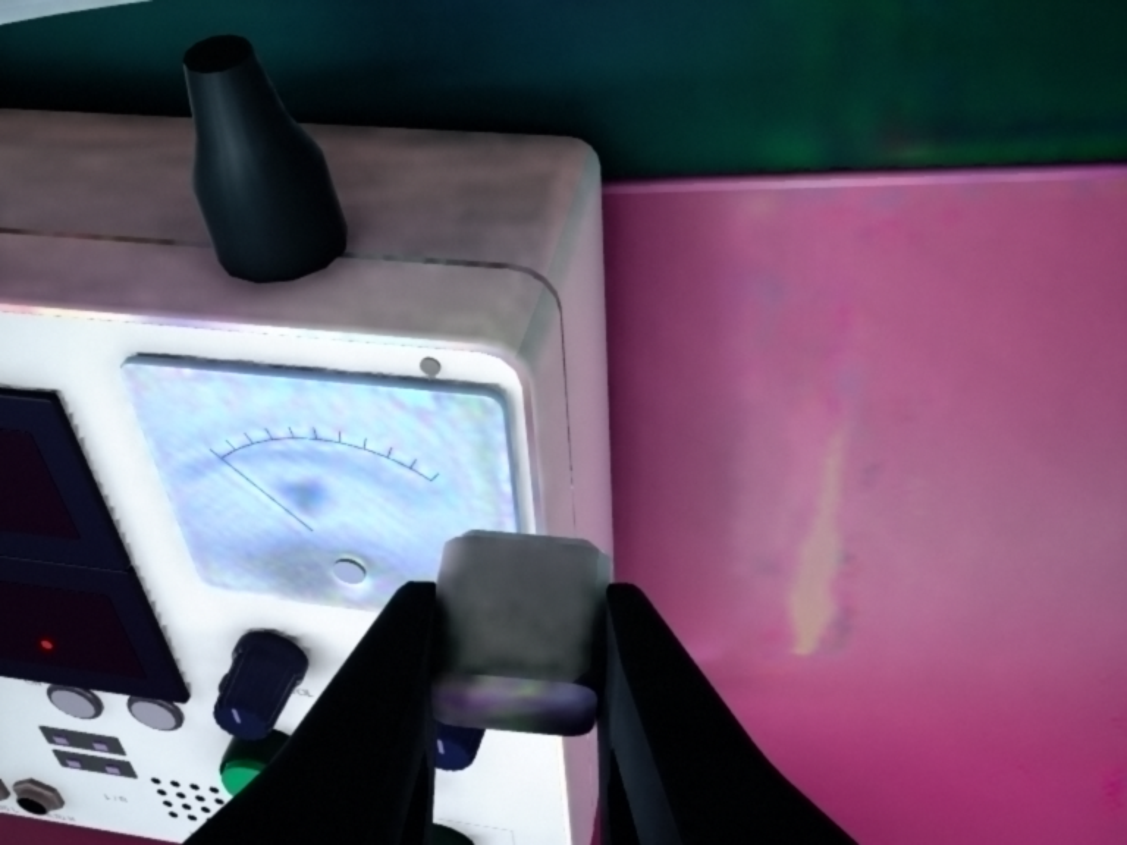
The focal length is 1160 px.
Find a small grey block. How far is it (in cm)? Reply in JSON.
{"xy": [542, 634], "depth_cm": 10.0}
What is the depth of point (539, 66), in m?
0.219
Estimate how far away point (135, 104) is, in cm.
24.2
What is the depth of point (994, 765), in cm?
32.7
